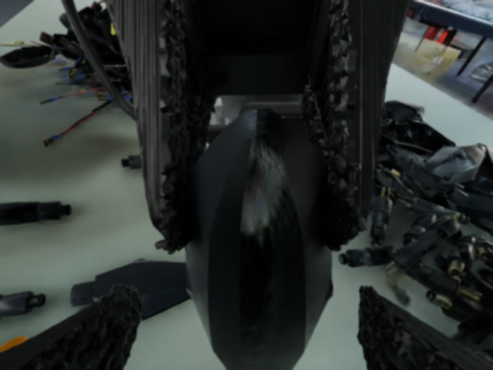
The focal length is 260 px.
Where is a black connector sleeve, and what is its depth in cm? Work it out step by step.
Location: (22, 299)
Edges: (20, 292), (24, 314)
Size in the image = √((24 - 20)² + (314 - 292)²) = 22 px
Actual size ≈ 1.5 cm
Depth = focal length × actual size / size in the image = 260 × 1.5 / 22 = 17.7 cm
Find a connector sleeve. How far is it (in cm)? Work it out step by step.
Location: (20, 217)
Edges: (35, 201), (36, 222)
Size in the image = √((36 - 35)² + (222 - 201)²) = 21 px
Actual size ≈ 1.8 cm
Depth = focal length × actual size / size in the image = 260 × 1.8 / 21 = 22.3 cm
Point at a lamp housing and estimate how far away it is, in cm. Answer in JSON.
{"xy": [274, 290], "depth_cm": 5.3}
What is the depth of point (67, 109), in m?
0.362
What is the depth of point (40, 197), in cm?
25.2
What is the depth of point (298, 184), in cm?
4.8
